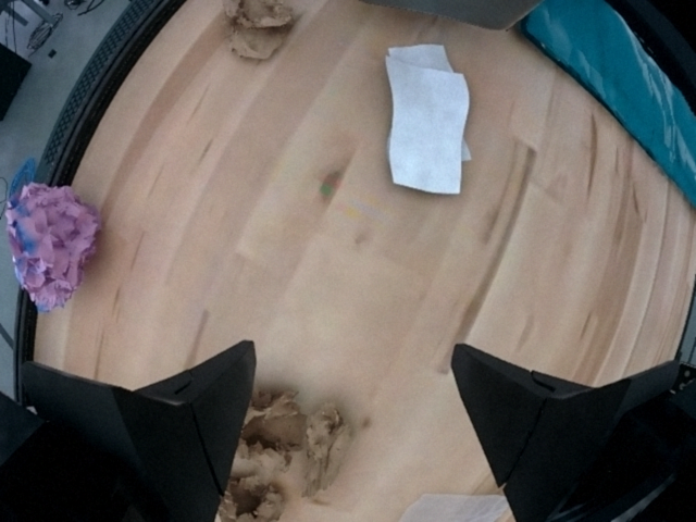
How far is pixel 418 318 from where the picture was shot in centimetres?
20.5

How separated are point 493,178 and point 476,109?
59 millimetres

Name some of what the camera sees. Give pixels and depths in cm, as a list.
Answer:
- white sheet (414, 134): 19.6 cm
- purple crumpled ball (56, 264): 12.9 cm
- flat brown crumpled paper (332, 438): 17.9 cm
- brown paper scrap (270, 19): 17.2 cm

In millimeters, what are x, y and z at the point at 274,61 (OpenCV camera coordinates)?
(-58, -156, 197)

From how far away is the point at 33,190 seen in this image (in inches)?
5.03

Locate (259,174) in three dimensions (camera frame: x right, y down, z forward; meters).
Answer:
(-0.061, -0.060, 0.198)

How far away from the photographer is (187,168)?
0.640 ft

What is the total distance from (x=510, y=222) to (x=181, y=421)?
233mm

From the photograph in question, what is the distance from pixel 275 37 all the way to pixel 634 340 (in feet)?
1.510

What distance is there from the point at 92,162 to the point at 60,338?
167mm

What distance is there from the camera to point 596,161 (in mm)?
213

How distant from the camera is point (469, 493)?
210 mm

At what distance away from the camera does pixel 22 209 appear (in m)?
0.117

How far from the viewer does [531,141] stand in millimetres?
209

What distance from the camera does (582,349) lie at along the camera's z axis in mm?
214
